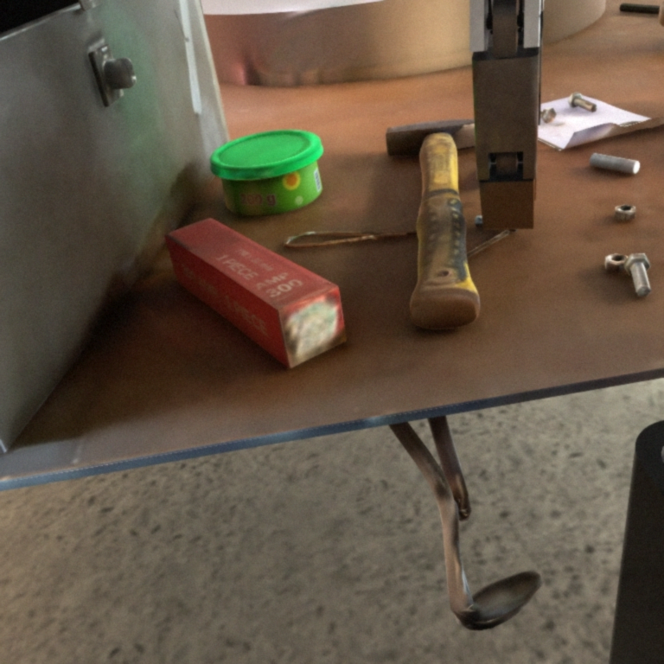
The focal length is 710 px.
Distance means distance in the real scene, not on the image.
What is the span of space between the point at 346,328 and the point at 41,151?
20.6cm

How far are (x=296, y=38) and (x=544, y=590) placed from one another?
864mm

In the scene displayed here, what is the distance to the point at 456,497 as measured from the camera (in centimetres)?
37.2

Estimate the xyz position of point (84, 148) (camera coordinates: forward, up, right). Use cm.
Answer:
(46.0, 11.9, -16.0)

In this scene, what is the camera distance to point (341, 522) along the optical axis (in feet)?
4.07

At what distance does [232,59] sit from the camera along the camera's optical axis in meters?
0.98

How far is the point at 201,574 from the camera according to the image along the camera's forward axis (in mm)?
1187

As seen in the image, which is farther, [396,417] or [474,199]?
[474,199]

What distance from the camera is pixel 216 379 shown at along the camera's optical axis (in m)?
0.41

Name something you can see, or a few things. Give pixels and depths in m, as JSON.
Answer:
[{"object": "small pin", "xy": [621, 162], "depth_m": 0.562}, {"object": "yellow handled hammer", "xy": [437, 283], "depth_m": 0.412}, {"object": "red box", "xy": [208, 259], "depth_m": 0.448}, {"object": "silver bolt", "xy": [637, 264], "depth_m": 0.427}]

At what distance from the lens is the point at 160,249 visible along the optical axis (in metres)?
0.57

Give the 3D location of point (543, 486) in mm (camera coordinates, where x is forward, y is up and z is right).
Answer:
(1251, -271, 371)

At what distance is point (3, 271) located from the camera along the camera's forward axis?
378mm

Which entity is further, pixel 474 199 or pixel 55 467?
pixel 474 199

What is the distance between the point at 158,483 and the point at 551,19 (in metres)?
1.04

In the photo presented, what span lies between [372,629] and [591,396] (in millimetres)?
673

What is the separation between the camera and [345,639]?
1.05 metres

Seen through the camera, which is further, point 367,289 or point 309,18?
point 309,18
